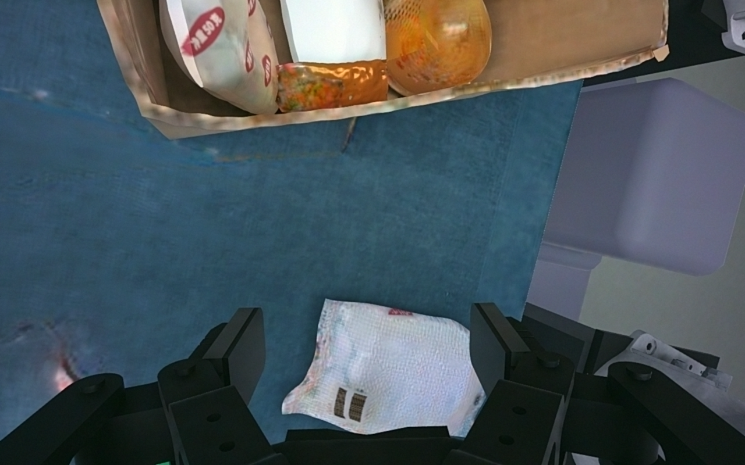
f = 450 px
Given the wrist camera frame, should the end effector be moved up or down to point directly at pixel (473, 60)? Answer: Shift up, then it points at pixel (473, 60).
Compute the depth of pixel (345, 20) in camera coordinates. Answer: Somewhere near 257 mm.
Are the gripper fingertips closer than 650 mm to pixel (466, 408)? True or false? Answer: true
Before grasping pixel (473, 60), should you move the gripper right? True or false? Answer: true
Gripper needs to face pixel (345, 20). What's the shift across and up/down? Answer: Jog 12 mm to the left and 128 mm up.
